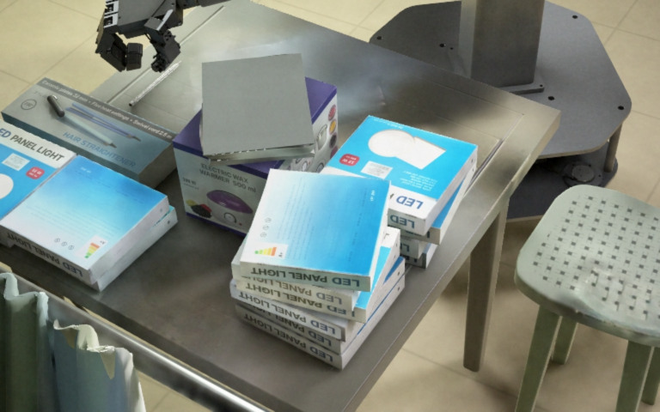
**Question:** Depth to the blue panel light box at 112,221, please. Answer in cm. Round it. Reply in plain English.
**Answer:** In this image, the depth of the blue panel light box at 112,221 is roughly 153 cm.

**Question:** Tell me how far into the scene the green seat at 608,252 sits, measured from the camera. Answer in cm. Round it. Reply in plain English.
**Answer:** The distance from the camera to the green seat at 608,252 comes out to 183 cm.

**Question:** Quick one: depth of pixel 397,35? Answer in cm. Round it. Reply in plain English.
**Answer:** The camera is separated from pixel 397,35 by 239 cm.

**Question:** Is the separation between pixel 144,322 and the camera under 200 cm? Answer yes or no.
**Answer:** yes

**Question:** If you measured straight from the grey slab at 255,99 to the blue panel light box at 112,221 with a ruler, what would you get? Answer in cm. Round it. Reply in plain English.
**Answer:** Going straight from the grey slab at 255,99 to the blue panel light box at 112,221 covers 27 cm.

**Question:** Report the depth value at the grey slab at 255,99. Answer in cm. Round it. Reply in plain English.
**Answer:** The camera sees the grey slab at 255,99 at a depth of 153 cm.

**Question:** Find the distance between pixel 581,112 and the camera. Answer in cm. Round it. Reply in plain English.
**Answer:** From the lens, pixel 581,112 is about 218 cm away.

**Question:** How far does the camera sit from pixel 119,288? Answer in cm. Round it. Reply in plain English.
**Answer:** The camera is separated from pixel 119,288 by 153 cm.

